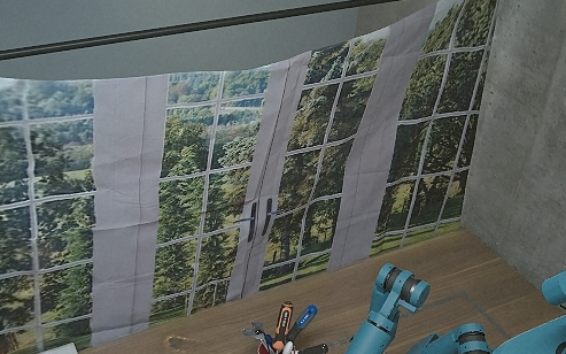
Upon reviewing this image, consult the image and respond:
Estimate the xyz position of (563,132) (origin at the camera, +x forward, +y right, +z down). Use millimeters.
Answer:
(1951, 773, -122)

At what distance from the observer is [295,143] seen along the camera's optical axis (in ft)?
5.825

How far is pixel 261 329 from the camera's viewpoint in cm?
178.5

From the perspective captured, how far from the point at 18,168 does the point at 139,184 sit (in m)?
0.266

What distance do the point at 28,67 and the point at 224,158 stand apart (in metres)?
0.872

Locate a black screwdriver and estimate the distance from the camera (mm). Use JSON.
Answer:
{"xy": [313, 349], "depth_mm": 1688}

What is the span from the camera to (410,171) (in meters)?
2.127

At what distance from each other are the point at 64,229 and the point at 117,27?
904 millimetres

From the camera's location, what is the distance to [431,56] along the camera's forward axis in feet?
6.279

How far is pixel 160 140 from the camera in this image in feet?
5.045

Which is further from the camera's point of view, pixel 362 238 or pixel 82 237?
pixel 362 238

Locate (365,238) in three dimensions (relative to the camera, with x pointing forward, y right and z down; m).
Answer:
(2.182, 0.255, 0.189)

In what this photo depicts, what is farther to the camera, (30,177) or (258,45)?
(258,45)

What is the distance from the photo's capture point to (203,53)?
245.7 cm

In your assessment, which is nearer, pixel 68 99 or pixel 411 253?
pixel 68 99

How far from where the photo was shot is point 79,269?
1.663 meters

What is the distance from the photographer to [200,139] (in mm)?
1592

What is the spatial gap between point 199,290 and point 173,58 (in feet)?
2.850
